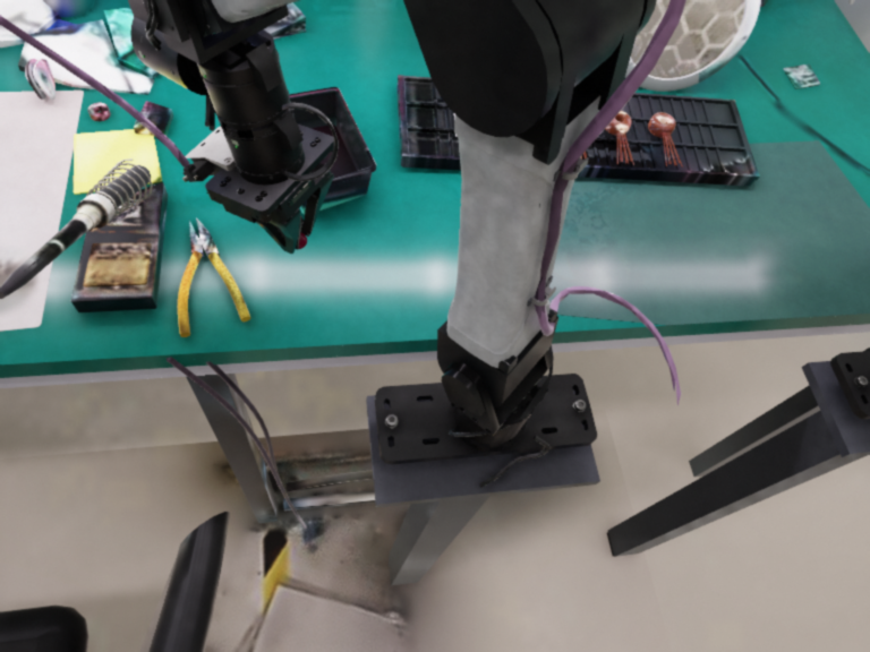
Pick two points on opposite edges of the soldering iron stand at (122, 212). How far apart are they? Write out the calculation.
True span ≈ 15.3 cm
Edges: (113, 311), (128, 159)
Span in pixels = √((128 − 113)² + (311 − 159)²) = 153 px
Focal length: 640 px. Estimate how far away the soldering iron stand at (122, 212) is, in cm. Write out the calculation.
Depth = focal length × true span ÷ span in pixels = 640 × 15.3 ÷ 153 = 64.0 cm
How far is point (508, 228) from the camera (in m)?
0.349
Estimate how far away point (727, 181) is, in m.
0.827
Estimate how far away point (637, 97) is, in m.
0.873
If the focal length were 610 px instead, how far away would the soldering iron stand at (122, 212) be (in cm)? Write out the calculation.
Depth = focal length × true span ÷ span in pixels = 610 × 15.3 ÷ 153 = 61.0 cm
